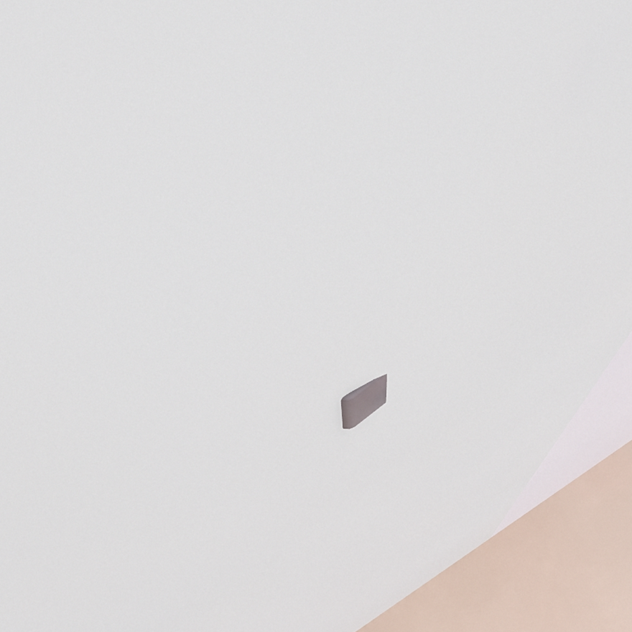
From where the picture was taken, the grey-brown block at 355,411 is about 0.292 m away.
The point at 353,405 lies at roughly 0.286 m from the camera.
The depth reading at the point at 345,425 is 0.303 m.
